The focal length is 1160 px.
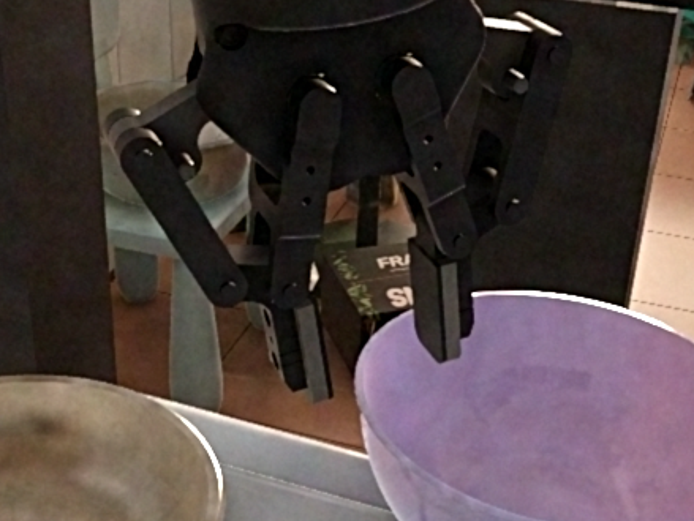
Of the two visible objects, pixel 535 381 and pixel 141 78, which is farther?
pixel 141 78

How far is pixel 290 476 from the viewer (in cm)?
47.0

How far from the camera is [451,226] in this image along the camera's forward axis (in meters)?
0.347

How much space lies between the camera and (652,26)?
741mm

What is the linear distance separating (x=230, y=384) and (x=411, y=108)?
1.579 meters

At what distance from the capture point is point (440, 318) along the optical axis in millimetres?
361

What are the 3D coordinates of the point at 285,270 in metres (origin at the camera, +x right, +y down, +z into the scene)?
(-0.018, 0.003, 0.332)

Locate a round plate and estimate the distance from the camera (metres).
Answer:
(24, 483), 0.450 metres

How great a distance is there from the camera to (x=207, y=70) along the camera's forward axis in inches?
11.90

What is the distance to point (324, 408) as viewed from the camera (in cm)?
181.7

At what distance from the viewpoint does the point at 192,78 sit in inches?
12.41

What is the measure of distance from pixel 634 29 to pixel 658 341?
338 mm

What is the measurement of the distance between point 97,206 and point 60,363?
154 mm

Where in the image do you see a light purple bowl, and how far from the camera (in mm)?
(476, 461), 472 mm

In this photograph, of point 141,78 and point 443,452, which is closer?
point 443,452

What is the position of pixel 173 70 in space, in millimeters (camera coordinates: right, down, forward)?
(-334, -365, 2230)

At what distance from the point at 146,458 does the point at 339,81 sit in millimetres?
200

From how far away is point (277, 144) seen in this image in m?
0.315
